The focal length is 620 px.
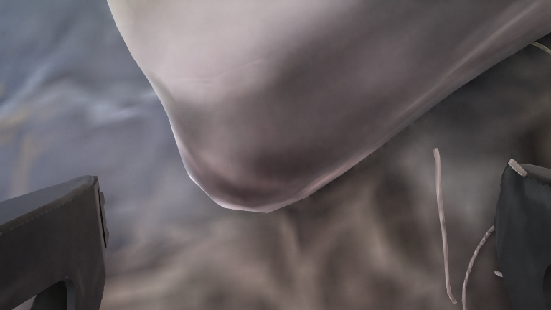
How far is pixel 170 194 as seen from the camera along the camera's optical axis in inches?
5.35

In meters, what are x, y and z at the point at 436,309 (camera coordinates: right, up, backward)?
(0.027, -0.026, -0.106)

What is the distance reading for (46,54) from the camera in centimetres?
16.0

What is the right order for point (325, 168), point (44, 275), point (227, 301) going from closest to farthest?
point (44, 275) < point (325, 168) < point (227, 301)

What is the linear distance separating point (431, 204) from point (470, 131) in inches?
0.68

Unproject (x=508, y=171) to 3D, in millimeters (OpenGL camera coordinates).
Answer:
(36, -3, -97)

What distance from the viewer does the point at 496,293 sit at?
10.3cm

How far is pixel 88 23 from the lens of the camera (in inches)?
6.29

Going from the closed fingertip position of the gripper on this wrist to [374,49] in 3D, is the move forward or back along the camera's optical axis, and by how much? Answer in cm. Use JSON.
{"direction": "back", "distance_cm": 2.6}

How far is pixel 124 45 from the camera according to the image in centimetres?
15.5

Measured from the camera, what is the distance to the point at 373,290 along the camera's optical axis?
112 millimetres

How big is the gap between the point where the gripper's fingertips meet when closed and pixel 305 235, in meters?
0.023

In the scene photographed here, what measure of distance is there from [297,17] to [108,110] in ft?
0.301

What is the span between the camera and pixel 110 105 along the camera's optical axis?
0.150 metres

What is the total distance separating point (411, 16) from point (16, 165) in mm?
112

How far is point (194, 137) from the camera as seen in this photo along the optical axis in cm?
8.8

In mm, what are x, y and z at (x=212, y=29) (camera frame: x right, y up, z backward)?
(-7, 14, -72)

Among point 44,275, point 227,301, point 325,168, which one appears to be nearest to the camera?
point 44,275

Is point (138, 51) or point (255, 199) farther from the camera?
point (255, 199)

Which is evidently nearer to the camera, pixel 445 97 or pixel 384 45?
pixel 384 45

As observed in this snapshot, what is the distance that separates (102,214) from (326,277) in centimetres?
4.3

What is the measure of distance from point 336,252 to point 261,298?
17 mm

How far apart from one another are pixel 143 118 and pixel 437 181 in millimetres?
76

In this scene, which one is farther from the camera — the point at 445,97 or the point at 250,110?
the point at 445,97

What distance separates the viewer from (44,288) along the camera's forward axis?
2.88 inches

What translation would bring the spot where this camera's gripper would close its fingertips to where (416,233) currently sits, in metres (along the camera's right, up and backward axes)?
(0.021, -0.006, -0.011)

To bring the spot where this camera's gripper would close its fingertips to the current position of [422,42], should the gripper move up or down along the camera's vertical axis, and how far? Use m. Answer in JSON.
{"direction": "up", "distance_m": 0.022}
